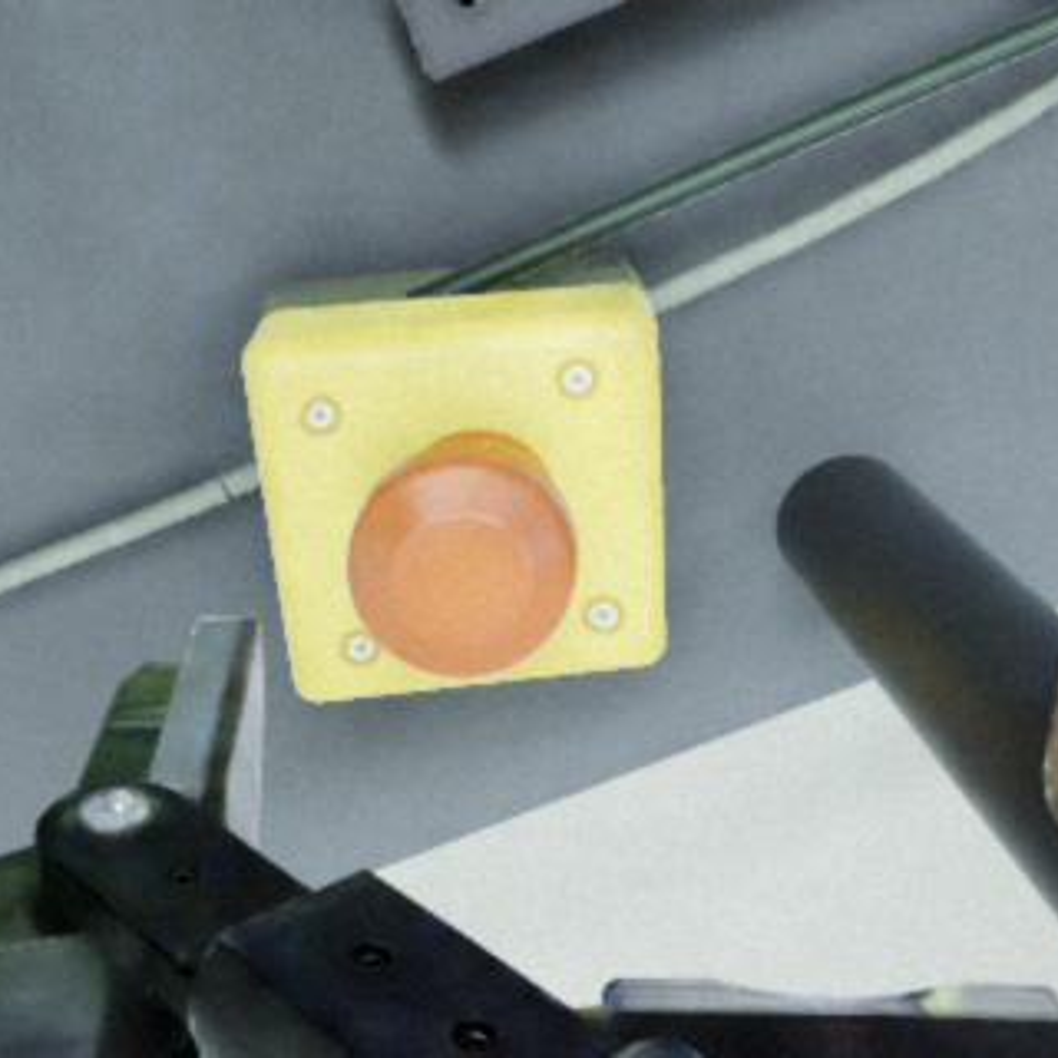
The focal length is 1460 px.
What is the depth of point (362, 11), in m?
0.29
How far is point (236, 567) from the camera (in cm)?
32.5
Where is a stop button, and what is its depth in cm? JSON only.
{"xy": [428, 543], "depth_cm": 22.8}
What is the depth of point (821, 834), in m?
1.29
